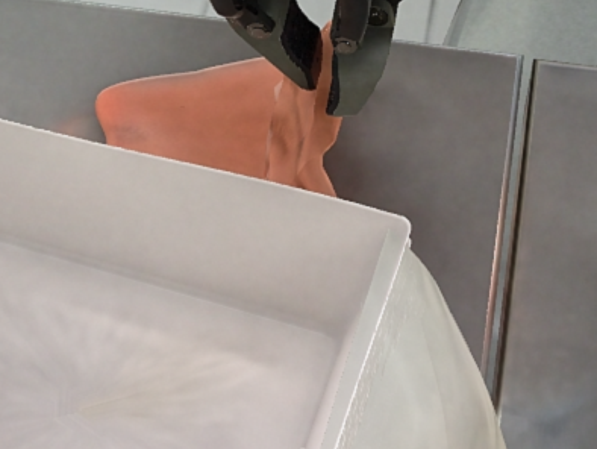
Relative to the camera, the spot at [567, 266] sits at a depth of 58.0 cm.
Relative to the camera, the spot at [117, 126] sits at a depth of 61.6 cm.
Relative to the camera, the spot at [237, 214] sits at a depth of 45.5 cm.
Relative to the camera, the spot at [559, 90] sits at a depth of 62.8 cm.
Relative to the camera, the spot at [238, 128] sits at a depth of 61.2 cm.
Relative to the camera, the spot at [32, 278] sits at a depth of 49.0 cm.
Between the spot at [237, 214] and the spot at [559, 90], the distance is 22.9 cm.
From the lens, the spot at [300, 299] is about 46.9 cm away.
